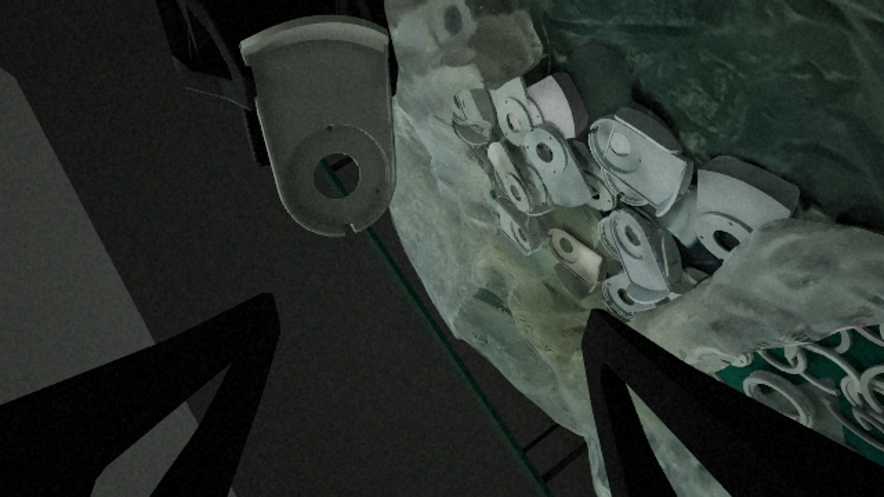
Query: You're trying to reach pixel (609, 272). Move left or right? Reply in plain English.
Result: From what I can see, right.
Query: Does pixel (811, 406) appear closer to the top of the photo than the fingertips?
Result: No.
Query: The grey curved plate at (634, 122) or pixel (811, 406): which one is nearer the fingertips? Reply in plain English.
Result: The answer is the grey curved plate at (634, 122).
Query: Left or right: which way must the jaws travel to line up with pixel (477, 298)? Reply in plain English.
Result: I'm going with right.
